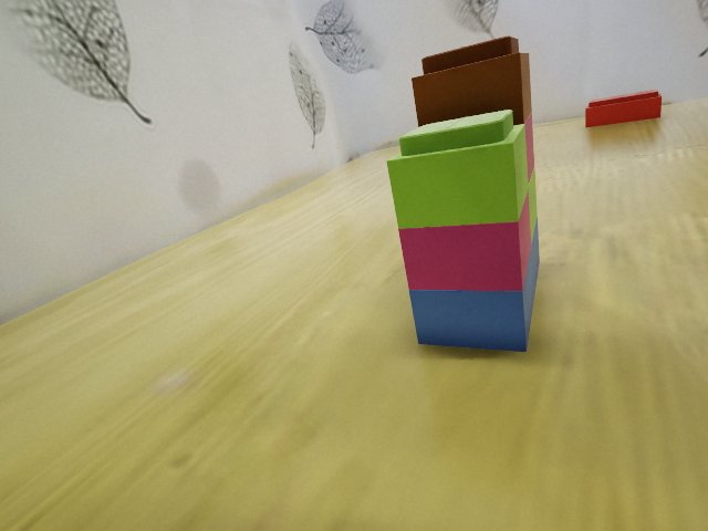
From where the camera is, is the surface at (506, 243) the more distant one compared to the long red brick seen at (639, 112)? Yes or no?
no
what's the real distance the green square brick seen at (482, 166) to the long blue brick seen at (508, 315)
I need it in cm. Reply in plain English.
About 4.2 centimeters apart.
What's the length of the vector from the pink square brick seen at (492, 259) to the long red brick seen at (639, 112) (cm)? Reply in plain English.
41.5 centimeters or so.
